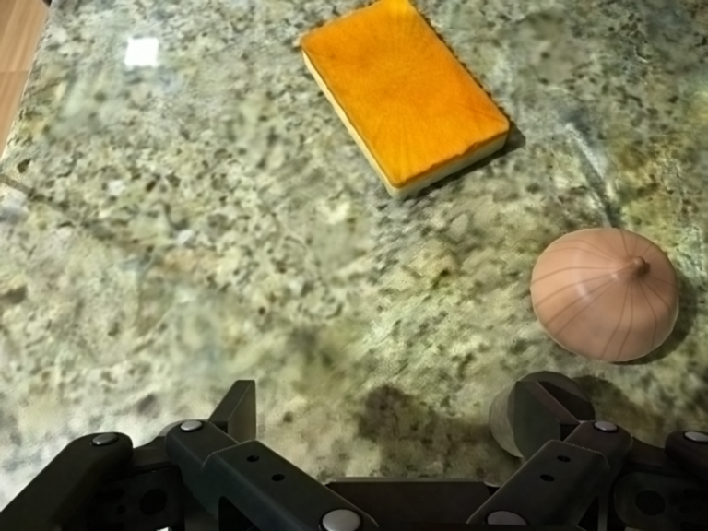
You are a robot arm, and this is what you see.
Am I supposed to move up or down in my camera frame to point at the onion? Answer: up
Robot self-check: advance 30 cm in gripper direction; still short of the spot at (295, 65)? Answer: no
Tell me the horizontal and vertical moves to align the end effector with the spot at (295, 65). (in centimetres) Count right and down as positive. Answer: -4.7, -15.6
